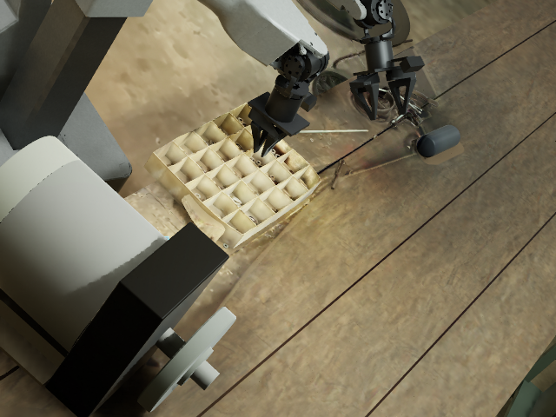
the large off-white cylinder @ 76,263 distance from the beige parts tray @ 175,155: 0.56 m.
the beige parts tray @ 175,155 depth from viewpoint: 2.05 m.
depth gap point 151,163 vs point 126,373: 0.42 m.
the large off-white cylinder @ 76,263 range from camera: 1.53 m.
viewer distance to point 43,135: 2.76 m.
point 474,386 z-depth: 2.10 m.
